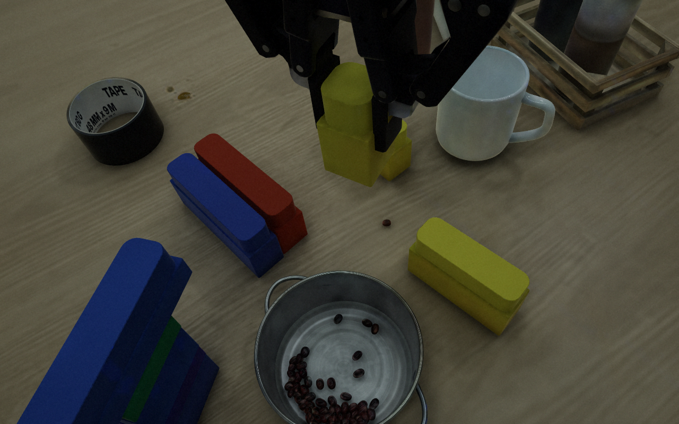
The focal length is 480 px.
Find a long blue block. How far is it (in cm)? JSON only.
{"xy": [95, 347], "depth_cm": 25.5}
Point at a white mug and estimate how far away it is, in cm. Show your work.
Pixel: (469, 104)
Endpoints: (459, 158), (529, 74)
Size in the image = √((529 - 459)² + (158 - 74)²) = 109 px
Real size ≈ 10.0 cm
Distance from the camera = focal length × real size / size in the image = 480 × 10.0 / 109 = 44.0 cm
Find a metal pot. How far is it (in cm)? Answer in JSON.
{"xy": [399, 339], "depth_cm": 39.2}
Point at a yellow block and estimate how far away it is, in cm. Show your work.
Pixel: (492, 291)
Endpoints: (416, 235), (518, 309)
Size in the image = √((518 - 416)² + (309 - 235)²) = 126 px
Real size ≈ 9.5 cm
Distance from the camera = focal length × real size / size in the image = 480 × 9.5 / 126 = 36.2 cm
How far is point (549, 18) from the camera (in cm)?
52.1
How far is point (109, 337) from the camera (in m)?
0.258
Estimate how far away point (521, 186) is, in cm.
47.3
